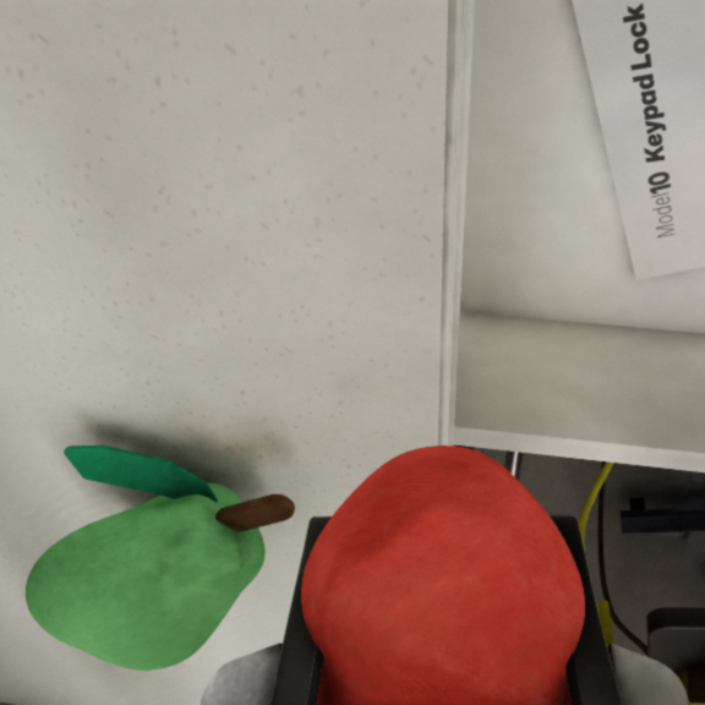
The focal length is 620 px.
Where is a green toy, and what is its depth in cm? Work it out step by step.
Position in the image: (152, 593)
Opposite edges: (122, 666), (182, 469)
Apparent span = √((182 - 122)² + (666 - 469)²) = 206 px
Physical span ≈ 6.7 cm
Depth = focal length × physical span / apparent span = 620 × 6.7 / 206 = 20.2 cm
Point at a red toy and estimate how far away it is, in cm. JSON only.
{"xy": [391, 591], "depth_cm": 9.2}
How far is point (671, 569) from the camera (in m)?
1.797
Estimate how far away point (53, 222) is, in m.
0.164
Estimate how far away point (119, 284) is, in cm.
17.5
